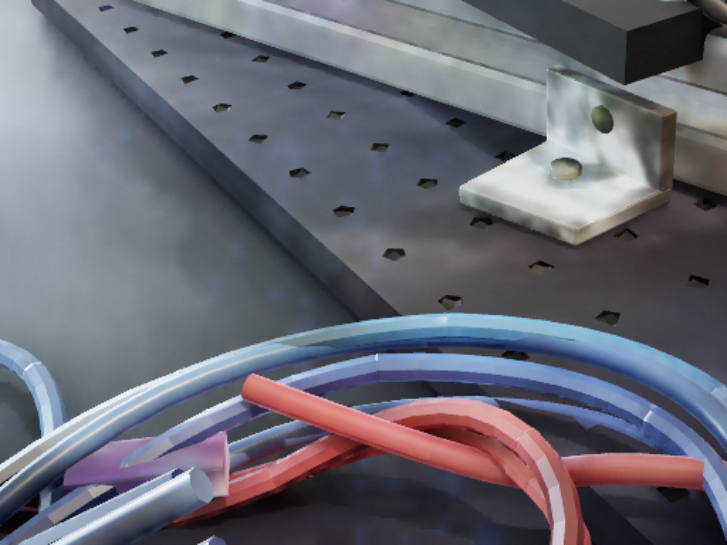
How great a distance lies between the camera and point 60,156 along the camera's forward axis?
0.41 meters

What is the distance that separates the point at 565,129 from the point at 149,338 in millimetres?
121

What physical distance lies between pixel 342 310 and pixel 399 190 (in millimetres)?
41

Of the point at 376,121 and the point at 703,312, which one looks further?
the point at 376,121

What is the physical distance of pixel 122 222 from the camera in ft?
1.21

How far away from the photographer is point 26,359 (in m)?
0.29

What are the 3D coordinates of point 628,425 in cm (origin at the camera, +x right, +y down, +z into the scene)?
(5.2, 3.0, 26.1)

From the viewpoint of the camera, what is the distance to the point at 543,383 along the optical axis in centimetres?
25.4

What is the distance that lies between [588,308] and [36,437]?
0.414 feet

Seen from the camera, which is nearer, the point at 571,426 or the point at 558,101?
the point at 571,426

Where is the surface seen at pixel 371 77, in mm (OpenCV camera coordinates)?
(2, -59, 401)

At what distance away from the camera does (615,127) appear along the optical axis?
1.086 feet

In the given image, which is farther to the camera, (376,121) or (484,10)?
(376,121)

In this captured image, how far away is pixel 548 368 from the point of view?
0.26m

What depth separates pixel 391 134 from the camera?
1.233 feet

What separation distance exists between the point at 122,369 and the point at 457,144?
11.7cm

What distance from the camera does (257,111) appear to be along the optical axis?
39.4 centimetres
